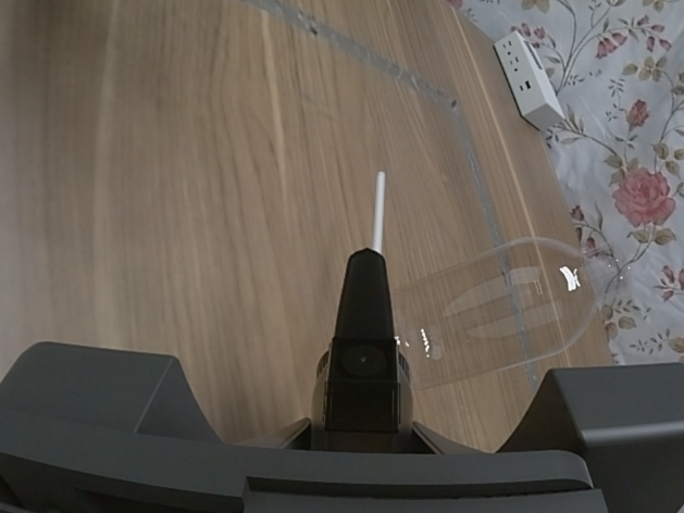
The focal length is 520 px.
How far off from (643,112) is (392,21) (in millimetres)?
401

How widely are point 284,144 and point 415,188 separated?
0.126 m

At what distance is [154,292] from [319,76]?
0.207 metres

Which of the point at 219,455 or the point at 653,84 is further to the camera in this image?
the point at 653,84

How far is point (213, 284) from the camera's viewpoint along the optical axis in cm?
22.6

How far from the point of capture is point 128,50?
0.232 metres

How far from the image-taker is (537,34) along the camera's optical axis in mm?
728

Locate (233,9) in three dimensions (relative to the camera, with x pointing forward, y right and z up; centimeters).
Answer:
(30.2, -7.1, 15.9)

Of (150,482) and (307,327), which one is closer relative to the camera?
(150,482)

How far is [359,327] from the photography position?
13.2 cm

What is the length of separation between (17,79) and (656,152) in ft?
2.277

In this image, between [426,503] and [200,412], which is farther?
[200,412]

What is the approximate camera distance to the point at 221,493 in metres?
0.036

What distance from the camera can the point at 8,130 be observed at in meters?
0.175

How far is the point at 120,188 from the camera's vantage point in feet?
0.679

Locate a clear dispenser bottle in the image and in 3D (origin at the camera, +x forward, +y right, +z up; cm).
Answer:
(506, 305), at (22.4, 7.4, -2.2)

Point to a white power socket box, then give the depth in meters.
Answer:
[545,105], 0.636 meters

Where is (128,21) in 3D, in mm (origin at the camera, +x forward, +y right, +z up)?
(238, -113, 123)

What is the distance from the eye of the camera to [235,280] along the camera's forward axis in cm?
23.6
